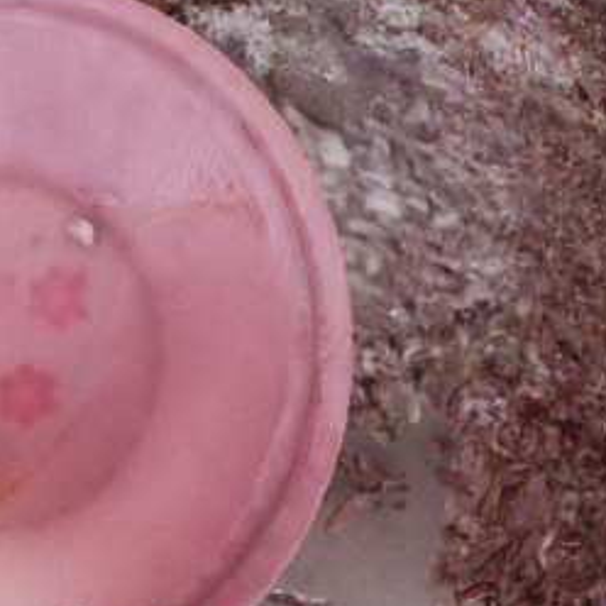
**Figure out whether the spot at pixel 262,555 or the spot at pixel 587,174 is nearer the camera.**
spot at pixel 262,555

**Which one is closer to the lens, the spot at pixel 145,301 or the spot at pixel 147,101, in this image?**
spot at pixel 147,101

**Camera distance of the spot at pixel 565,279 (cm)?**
41.5

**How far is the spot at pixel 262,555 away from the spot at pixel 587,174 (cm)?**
36.2

